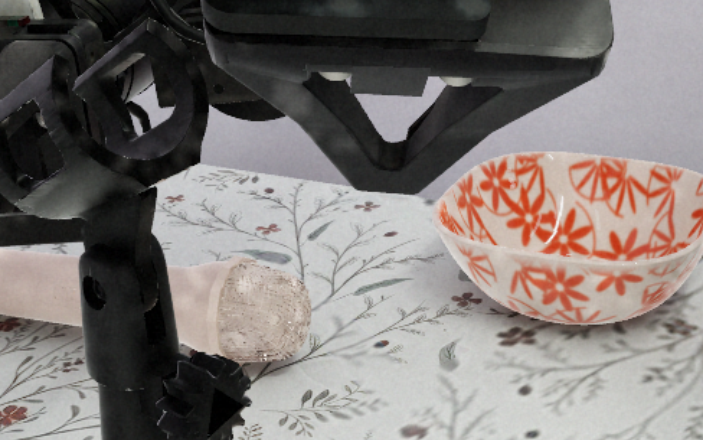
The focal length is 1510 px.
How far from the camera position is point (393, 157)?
1.015 feet

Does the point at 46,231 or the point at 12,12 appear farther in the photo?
the point at 12,12

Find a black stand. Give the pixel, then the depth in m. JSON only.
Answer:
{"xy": [120, 204], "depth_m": 0.371}

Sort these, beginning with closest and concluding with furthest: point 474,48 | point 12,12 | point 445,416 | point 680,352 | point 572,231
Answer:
1. point 474,48
2. point 12,12
3. point 445,416
4. point 680,352
5. point 572,231

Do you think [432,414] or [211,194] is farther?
[211,194]

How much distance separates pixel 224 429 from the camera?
0.385 meters

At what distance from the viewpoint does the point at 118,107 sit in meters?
0.393

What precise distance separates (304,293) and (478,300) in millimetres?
109

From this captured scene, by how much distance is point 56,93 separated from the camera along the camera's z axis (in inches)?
13.47

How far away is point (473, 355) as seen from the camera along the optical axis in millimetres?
702

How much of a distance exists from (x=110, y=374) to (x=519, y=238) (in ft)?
1.408

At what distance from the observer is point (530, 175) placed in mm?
799

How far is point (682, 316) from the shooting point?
732 mm

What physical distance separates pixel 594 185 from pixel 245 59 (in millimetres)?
563

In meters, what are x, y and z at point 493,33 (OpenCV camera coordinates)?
(0.024, -0.031, 0.252)

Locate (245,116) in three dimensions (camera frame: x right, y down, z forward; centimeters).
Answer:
(-4.0, -3.9, 57.0)

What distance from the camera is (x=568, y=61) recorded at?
0.819 ft

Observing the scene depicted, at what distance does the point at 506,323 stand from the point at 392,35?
1.627 ft
